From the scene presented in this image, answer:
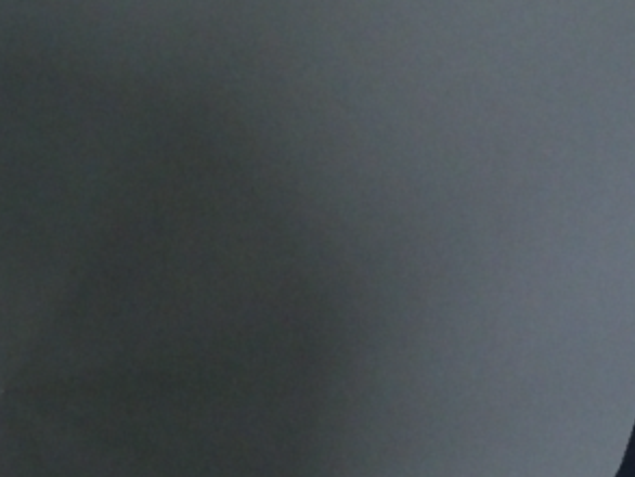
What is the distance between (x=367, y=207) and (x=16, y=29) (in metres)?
0.027

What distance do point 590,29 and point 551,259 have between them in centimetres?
1.1

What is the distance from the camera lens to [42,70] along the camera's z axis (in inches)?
2.97

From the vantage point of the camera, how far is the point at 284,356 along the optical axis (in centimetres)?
7.6

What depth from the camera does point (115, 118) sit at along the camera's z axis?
78 mm

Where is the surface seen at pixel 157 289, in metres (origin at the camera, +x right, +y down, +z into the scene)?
(-0.012, 0.004, 0.083)

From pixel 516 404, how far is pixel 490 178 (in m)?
0.013

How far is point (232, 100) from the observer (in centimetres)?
7.2

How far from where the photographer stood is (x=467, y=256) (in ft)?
0.178

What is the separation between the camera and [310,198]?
72 mm

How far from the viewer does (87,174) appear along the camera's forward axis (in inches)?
3.21

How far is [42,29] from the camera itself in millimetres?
72

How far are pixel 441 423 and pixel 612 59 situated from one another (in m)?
0.021

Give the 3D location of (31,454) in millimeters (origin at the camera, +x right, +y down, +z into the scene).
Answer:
(-21, 16, 78)

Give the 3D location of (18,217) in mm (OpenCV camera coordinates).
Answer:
(-23, -2, 82)

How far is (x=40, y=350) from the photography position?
0.081 metres
